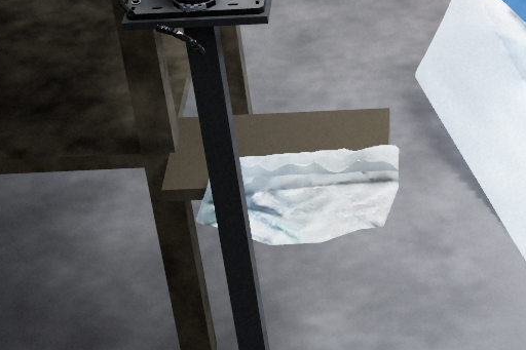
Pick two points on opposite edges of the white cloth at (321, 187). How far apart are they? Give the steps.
True size ≈ 16.1 cm
Endpoints: (318, 151), (326, 241)
Size in the image = √((326 - 318)² + (241 - 151)²) = 90 px
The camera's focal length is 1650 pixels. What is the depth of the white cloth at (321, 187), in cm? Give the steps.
Depth = focal length · true size / size in the image = 1650 · 16.1 / 90 = 295.2 cm
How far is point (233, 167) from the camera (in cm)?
256.1
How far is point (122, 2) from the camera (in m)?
2.34
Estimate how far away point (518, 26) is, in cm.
367.7
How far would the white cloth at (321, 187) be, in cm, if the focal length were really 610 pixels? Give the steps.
Depth = focal length · true size / size in the image = 610 · 16.1 / 90 = 109.1 cm
